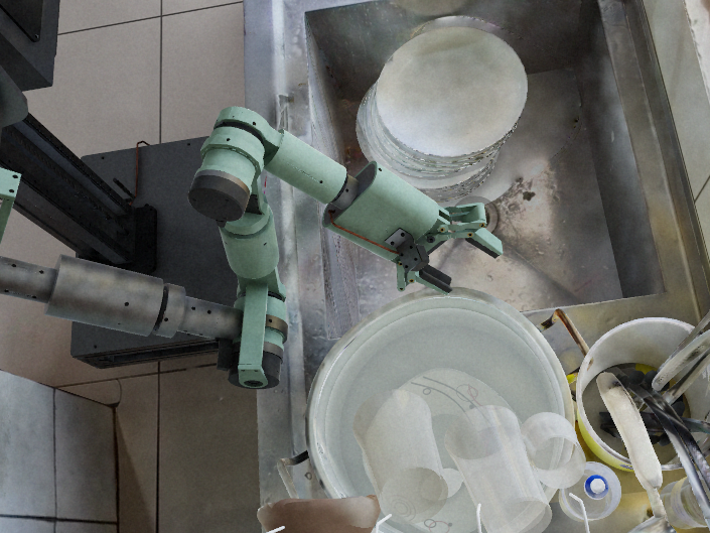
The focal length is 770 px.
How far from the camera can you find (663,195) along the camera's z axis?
3.703 feet

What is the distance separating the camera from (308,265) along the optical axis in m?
1.203

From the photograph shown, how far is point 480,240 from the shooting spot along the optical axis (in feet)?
2.921

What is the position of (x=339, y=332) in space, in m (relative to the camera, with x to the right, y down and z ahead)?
(-0.024, 0.108, 1.254)

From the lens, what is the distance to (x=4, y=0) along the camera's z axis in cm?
98.3

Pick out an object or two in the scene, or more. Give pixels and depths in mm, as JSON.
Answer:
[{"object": "drinking glasses", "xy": [505, 476], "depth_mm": 560}, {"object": "white plate", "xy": [447, 100], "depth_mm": 1378}, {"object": "brown rounded container", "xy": [319, 526], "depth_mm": 617}]

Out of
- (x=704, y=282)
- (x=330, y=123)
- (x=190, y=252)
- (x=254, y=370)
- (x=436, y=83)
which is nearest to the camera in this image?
(x=254, y=370)

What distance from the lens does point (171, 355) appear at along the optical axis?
1886 millimetres

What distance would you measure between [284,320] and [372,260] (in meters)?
0.521

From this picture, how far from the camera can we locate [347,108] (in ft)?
5.432

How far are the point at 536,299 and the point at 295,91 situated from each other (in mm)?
581

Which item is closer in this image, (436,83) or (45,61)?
(45,61)

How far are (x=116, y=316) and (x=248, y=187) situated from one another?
27.3 centimetres

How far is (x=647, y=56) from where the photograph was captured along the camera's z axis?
1.174 m

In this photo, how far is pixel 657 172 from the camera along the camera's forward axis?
114.3 centimetres

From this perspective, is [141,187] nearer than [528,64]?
No

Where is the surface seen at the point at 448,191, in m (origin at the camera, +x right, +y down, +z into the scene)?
(0.181, -0.145, 1.484)

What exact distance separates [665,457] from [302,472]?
0.496 m
